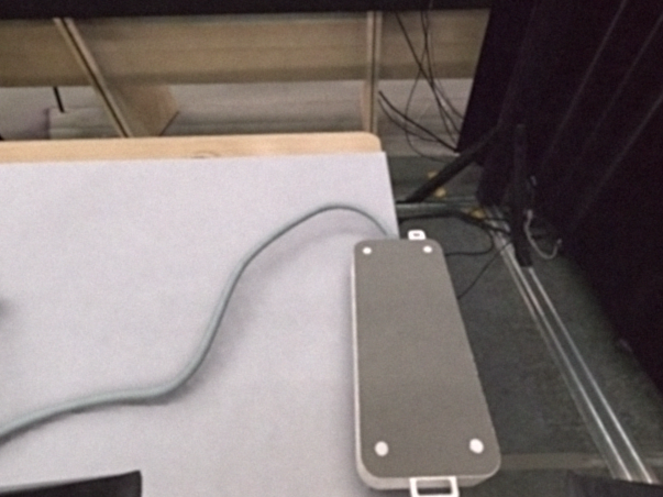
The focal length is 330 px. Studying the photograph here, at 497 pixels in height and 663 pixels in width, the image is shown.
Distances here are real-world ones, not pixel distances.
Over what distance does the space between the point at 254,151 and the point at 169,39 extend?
1315mm

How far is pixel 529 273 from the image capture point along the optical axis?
1.042m

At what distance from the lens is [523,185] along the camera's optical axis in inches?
42.32

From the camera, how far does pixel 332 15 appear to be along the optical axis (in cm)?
137.8

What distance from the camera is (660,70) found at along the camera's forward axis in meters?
0.836

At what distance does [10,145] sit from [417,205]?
116.4 cm

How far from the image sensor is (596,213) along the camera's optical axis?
980 millimetres

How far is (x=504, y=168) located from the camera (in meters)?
1.190

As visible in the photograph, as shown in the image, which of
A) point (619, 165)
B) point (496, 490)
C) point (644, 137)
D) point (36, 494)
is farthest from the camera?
point (619, 165)

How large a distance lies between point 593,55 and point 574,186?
0.431 metres

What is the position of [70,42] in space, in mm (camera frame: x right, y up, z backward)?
(-1004, 797, -1469)

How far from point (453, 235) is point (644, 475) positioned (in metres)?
0.836

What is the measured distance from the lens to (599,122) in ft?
3.398

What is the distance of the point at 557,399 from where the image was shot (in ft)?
2.499

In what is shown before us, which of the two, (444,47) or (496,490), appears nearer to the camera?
(496,490)

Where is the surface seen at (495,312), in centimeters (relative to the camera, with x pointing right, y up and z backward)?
(52.3, -20.8, -96.4)

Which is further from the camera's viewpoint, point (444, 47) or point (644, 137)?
point (444, 47)
